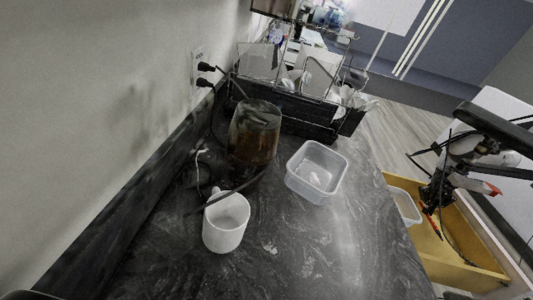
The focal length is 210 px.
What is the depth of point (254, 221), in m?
0.451
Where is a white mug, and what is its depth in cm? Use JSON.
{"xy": [230, 225], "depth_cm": 42.3}
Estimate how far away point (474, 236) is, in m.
0.683
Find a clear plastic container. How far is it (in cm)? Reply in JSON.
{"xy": [329, 172], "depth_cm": 63.5}
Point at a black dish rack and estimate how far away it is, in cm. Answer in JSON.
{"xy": [296, 112], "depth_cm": 69.7}
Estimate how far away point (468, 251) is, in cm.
68.9
